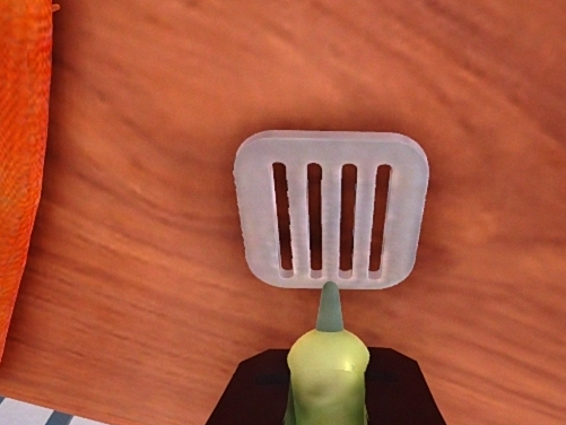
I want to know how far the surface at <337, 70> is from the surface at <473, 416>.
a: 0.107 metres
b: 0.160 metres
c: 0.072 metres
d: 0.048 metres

a

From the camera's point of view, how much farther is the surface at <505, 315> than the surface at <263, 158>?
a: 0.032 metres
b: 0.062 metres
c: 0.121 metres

a

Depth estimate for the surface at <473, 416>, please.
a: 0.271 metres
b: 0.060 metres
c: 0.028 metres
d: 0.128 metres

d

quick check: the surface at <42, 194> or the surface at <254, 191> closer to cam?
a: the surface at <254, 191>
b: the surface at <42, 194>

a

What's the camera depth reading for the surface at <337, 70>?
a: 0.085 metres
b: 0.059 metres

a

